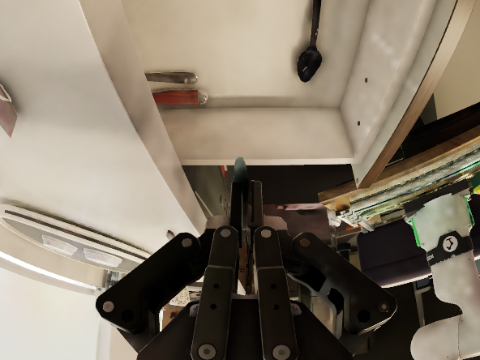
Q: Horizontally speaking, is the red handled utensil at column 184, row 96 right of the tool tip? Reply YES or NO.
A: NO.
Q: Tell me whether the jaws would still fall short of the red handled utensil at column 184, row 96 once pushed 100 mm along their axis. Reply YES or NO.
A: YES.
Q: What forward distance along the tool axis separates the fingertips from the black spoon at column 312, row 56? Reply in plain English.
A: The gripper's remaining advance to be level with the black spoon at column 312, row 56 is 166 mm.
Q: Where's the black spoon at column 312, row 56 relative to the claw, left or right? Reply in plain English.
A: Relative to the gripper, the black spoon at column 312, row 56 is on the right.
